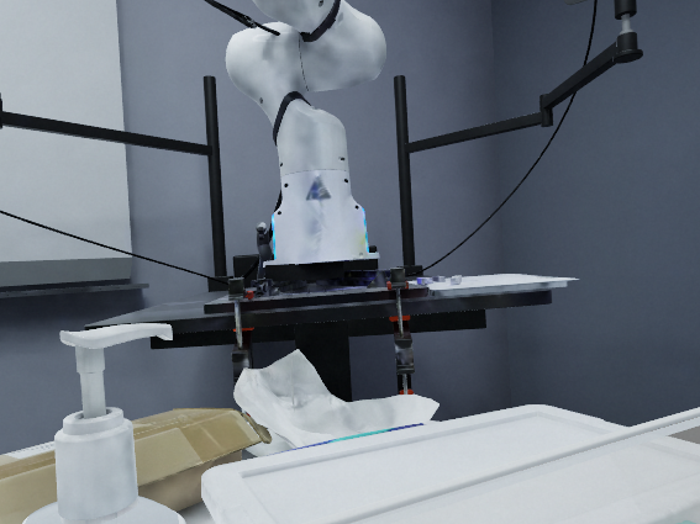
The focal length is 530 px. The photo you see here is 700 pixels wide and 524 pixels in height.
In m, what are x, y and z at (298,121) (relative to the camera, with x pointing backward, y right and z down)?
(-0.799, -0.079, -0.213)

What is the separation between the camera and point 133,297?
1.485 metres

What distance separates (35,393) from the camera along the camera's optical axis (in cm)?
132.0

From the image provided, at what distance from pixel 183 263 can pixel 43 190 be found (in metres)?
0.419

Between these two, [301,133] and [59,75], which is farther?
[59,75]

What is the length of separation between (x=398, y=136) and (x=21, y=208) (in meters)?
0.987

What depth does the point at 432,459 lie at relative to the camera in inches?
15.41

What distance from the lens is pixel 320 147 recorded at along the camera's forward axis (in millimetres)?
799

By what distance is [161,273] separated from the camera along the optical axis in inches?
60.53

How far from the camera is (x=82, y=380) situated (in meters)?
0.194

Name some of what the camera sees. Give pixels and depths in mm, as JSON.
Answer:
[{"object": "soap dispenser", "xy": [129, 523], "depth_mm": 186}]

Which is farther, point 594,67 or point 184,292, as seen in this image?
point 184,292

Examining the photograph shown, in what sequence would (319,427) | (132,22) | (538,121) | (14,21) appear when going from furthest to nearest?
(132,22)
(14,21)
(538,121)
(319,427)

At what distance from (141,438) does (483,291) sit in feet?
1.506

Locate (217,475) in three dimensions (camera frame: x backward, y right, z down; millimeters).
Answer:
(-358, -91, 146)

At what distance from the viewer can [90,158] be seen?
1.400 metres

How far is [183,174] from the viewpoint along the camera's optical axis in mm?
1591

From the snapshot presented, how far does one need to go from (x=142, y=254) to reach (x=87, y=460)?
1416 millimetres
